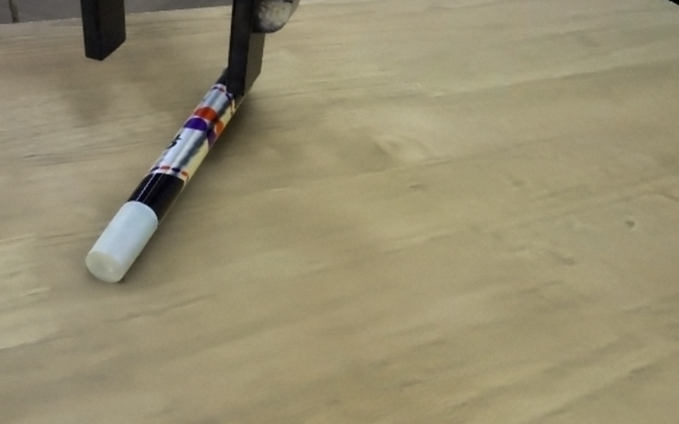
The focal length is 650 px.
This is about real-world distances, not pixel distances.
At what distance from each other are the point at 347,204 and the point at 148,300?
0.093 metres

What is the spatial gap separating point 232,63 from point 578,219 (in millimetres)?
154

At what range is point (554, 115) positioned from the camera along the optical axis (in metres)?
0.348

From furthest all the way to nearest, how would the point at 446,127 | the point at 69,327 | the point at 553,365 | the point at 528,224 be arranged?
the point at 446,127 → the point at 528,224 → the point at 553,365 → the point at 69,327

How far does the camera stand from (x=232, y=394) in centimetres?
18.3

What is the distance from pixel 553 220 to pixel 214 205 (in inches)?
5.39

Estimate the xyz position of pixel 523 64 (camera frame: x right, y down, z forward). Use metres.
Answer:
(0.104, -0.085, 0.394)

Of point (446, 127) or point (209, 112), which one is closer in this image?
point (209, 112)

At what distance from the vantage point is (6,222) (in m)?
0.223

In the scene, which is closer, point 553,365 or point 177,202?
point 553,365

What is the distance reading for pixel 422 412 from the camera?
189mm

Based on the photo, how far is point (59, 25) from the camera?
35.6cm

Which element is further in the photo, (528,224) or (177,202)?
(528,224)

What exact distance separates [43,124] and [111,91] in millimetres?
41

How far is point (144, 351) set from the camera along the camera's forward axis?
0.189m

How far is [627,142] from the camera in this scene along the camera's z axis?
0.336m

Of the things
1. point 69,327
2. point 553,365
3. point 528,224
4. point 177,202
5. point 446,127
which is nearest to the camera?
point 69,327

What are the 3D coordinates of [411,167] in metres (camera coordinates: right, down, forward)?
(0.031, -0.019, 0.291)

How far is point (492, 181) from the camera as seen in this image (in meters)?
0.291

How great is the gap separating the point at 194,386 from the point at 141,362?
18mm

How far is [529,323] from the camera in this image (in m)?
0.225

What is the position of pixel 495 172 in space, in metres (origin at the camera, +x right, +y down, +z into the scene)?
(0.068, -0.017, 0.297)

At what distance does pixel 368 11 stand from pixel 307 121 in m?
0.153
